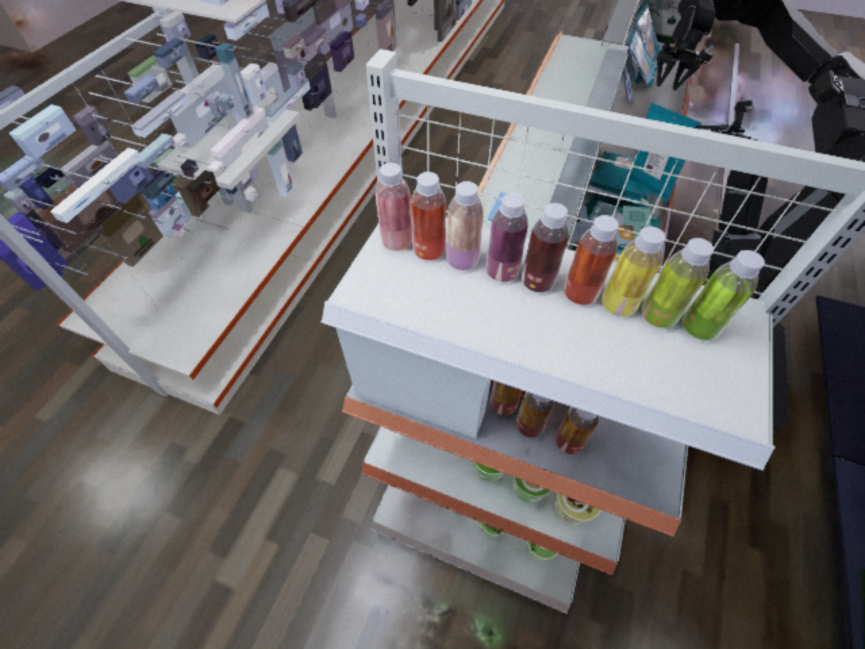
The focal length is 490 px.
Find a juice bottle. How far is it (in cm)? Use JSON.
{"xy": [546, 231], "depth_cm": 79.5}
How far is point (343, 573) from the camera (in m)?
1.87
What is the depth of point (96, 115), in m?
1.83
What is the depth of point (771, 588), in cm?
183.0
